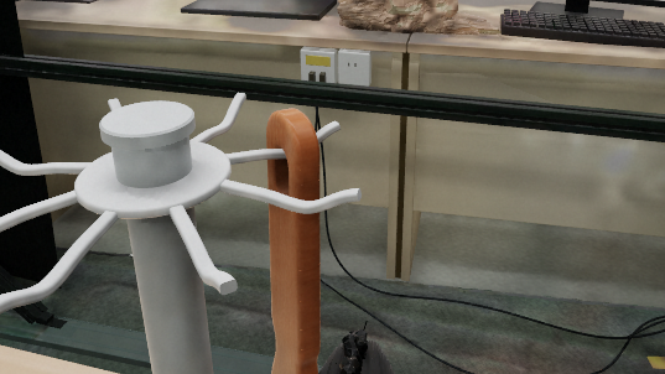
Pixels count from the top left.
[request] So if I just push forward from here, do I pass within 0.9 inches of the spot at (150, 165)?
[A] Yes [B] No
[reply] B
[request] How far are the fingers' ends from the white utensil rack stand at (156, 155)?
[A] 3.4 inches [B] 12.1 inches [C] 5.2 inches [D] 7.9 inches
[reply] A
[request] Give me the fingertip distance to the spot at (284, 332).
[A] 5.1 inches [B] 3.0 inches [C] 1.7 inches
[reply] A
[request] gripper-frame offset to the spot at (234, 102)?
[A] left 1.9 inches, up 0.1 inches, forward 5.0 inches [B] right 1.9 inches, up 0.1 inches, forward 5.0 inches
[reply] A
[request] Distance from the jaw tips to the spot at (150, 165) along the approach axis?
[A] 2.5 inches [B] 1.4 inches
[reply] A
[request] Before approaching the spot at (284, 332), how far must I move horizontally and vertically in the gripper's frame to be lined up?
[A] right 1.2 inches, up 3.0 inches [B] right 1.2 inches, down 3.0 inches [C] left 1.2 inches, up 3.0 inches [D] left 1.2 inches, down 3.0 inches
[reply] D
